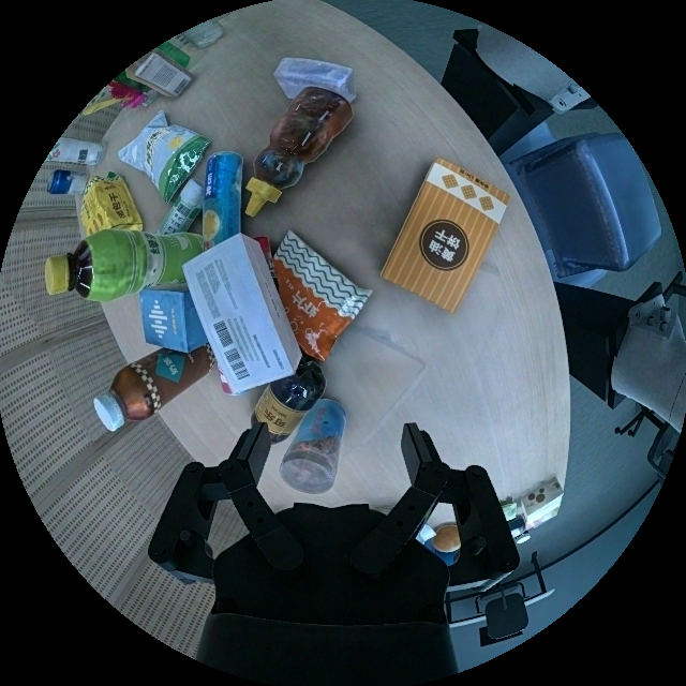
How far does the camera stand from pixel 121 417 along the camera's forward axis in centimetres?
15.5

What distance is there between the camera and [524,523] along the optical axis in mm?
328

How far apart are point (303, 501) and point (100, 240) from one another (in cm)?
49.3

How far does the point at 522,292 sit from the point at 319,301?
23.6cm

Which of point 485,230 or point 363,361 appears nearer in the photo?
point 485,230

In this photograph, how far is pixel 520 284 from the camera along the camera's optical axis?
224 millimetres

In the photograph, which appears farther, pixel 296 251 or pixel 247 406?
pixel 247 406

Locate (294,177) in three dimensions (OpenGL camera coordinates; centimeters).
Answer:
(-4.9, 16.5, -19.8)

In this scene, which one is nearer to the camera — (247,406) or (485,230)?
(485,230)

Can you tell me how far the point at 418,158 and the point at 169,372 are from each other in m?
0.36

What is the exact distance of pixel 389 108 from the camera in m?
0.18

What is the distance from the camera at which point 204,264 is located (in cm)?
17.1

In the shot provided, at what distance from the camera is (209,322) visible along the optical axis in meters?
0.18

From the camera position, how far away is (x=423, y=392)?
0.932 ft

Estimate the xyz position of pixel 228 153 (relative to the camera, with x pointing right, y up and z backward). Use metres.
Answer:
(-0.125, 0.207, -0.185)

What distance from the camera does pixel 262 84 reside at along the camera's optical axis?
0.18m

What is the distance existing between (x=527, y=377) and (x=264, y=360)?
32.4 centimetres
